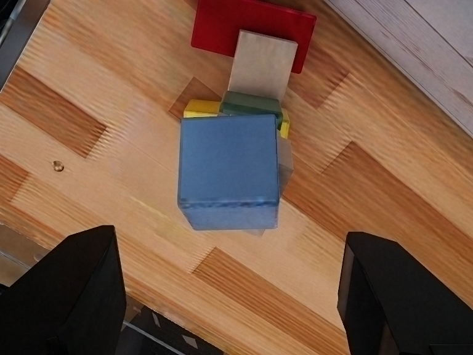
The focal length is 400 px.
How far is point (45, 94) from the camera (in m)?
0.250
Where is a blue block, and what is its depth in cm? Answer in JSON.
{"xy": [216, 166], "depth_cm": 11.8}
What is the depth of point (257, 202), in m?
0.114
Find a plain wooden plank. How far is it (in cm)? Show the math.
Location: (268, 65)
Edges: (233, 60), (290, 74)
Size in pixels = √((290 − 233)² + (74 − 60)²) = 59 px
Actual size ≈ 2.9 cm
Distance from the camera = focal length × actual size / size in pixels = 400 × 2.9 / 59 = 19.7 cm
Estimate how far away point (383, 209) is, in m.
0.280
